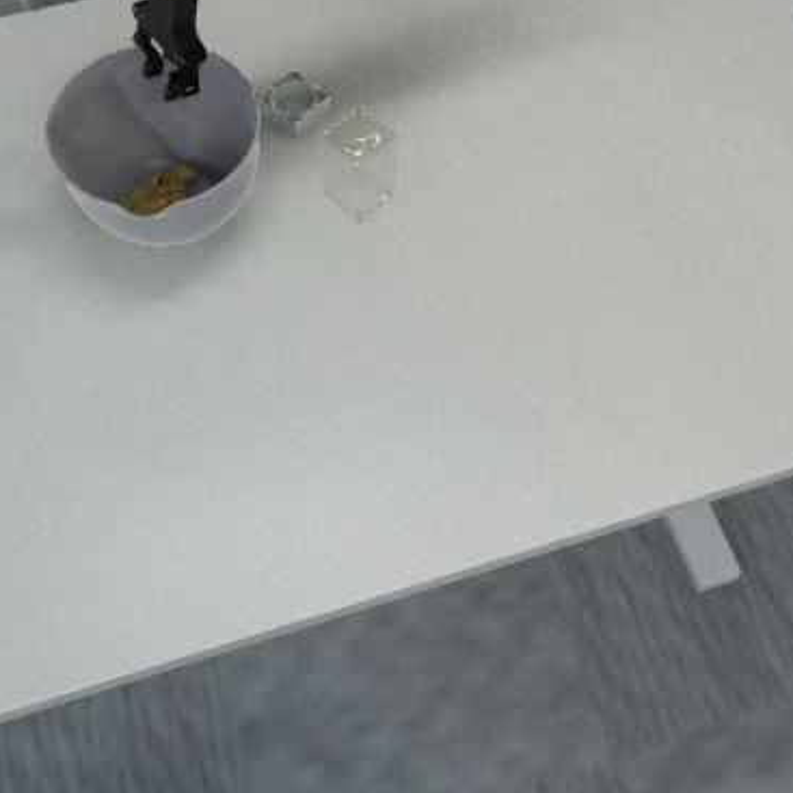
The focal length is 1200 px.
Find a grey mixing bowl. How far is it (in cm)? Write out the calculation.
Location: (137, 128)
Edges: (45, 139), (258, 152)
Size in the image = √((258 - 45)² + (152 - 139)²) = 213 px
Actual size ≈ 20.9 cm
Depth = focal length × actual size / size in the image = 1200 × 20.9 / 213 = 117.7 cm
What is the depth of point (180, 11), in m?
1.10
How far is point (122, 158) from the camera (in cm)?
128.0
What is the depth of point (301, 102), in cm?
135.5
